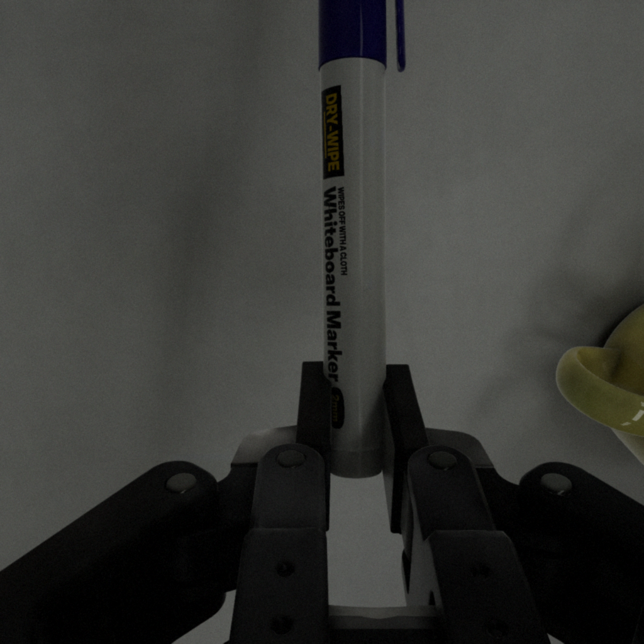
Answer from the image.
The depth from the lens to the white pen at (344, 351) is one hundred forty-two millimetres.
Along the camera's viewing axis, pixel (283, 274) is two hundred ninety-five millimetres out.
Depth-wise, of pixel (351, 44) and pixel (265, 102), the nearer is pixel (351, 44).
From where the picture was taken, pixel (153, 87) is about two hundred sixty-six millimetres away.
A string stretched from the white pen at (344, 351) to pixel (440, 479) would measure forty-two millimetres.
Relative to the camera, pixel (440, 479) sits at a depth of one hundred eight millimetres.
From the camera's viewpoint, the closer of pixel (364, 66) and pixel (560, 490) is pixel (560, 490).
